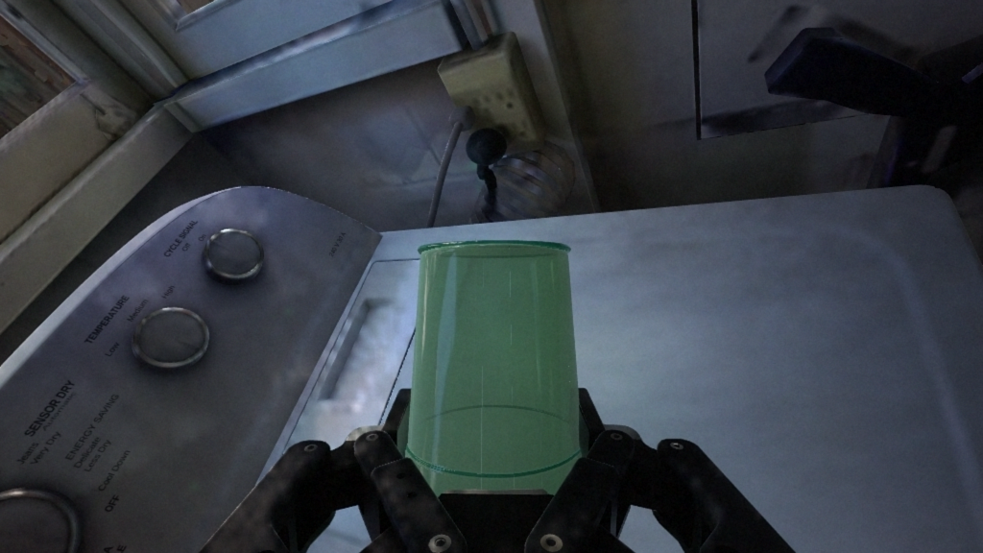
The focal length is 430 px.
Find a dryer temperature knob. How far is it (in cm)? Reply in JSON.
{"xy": [176, 347], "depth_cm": 34.8}
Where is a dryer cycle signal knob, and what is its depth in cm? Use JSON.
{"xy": [234, 261], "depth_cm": 39.3}
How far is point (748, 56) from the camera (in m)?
0.413
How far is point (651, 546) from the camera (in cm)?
24.4
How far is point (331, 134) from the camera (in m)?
0.606
